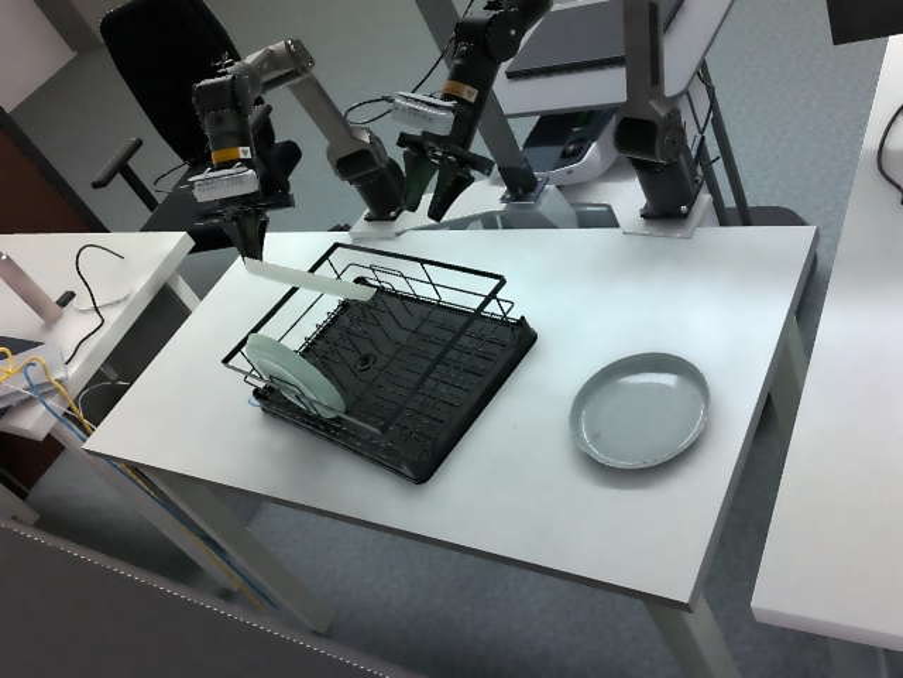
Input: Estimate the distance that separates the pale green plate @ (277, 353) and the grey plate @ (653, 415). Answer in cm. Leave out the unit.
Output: 53
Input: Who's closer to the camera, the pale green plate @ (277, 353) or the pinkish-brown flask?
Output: pale green plate
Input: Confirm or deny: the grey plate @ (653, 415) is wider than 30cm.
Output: No.
